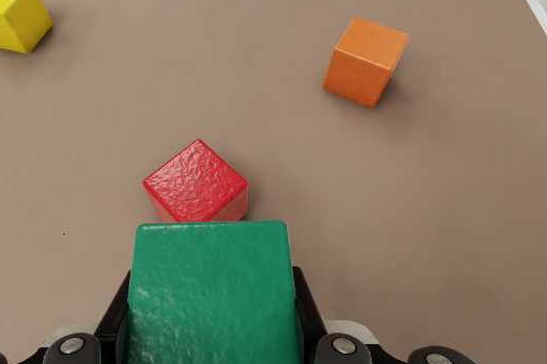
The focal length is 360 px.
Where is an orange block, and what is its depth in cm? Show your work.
Position in the image: (369, 68)
Edge pixels: (344, 96), (380, 24)
Size in the image = √((380 - 344)² + (96 - 24)²) = 80 px
Real size ≈ 6.6 cm
Depth = focal length · real size / size in the image = 360 · 6.6 / 80 = 29.7 cm
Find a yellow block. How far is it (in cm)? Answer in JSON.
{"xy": [13, 10], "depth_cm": 33.0}
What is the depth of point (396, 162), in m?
0.289
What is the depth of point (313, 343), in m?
0.090
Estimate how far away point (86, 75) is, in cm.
34.5
